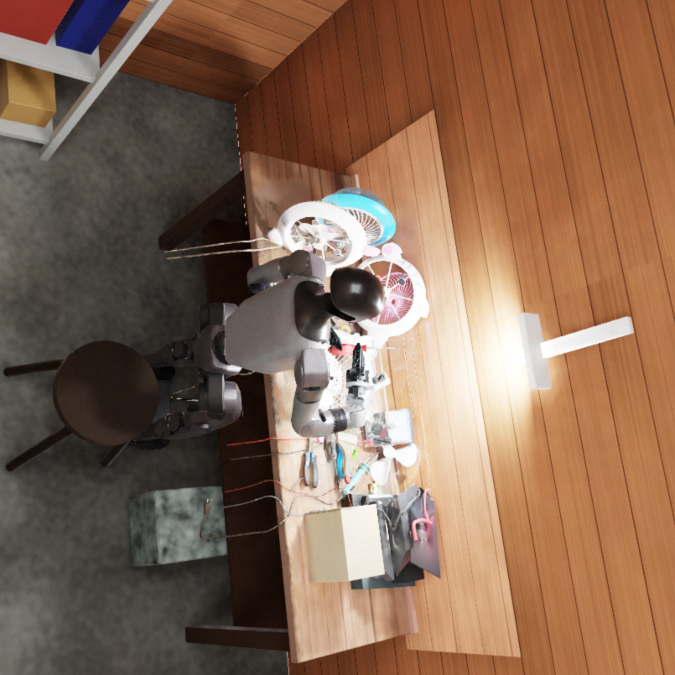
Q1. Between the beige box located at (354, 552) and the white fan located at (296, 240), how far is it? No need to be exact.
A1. 1.0 m

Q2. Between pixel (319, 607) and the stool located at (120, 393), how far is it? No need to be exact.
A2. 0.8 m

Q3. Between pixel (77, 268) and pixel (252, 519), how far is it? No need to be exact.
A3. 1.1 m

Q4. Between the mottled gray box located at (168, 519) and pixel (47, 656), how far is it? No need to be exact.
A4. 0.5 m

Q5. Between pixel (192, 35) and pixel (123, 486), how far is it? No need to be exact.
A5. 1.6 m

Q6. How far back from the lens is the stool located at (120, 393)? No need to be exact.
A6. 2.2 m

